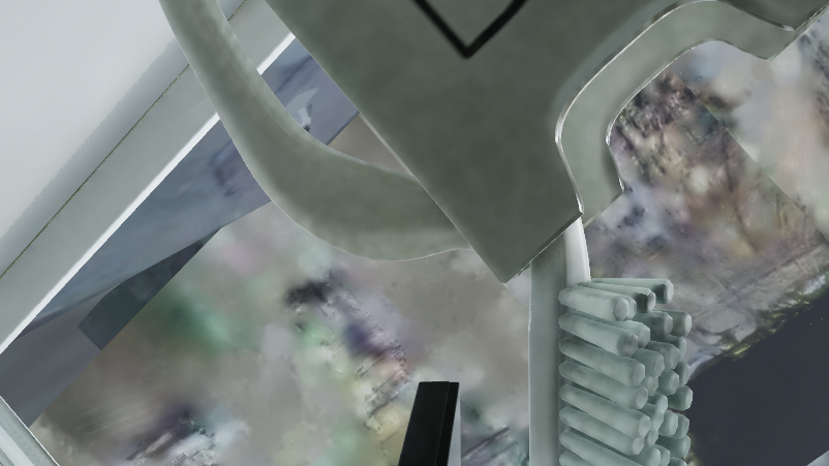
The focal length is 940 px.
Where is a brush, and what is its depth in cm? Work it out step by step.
Position in the image: (585, 367)
Edge pixels: (529, 384), (687, 382)
Size in pixels = √((687 - 529)² + (384 - 382)²) = 158 px
Physical size ≈ 4.0 cm
Depth = focal length · physical size / size in pixels = 940 · 4.0 / 158 = 23.8 cm
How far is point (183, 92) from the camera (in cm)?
43.2
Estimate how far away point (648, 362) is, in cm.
21.8
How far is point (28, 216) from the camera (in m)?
0.439
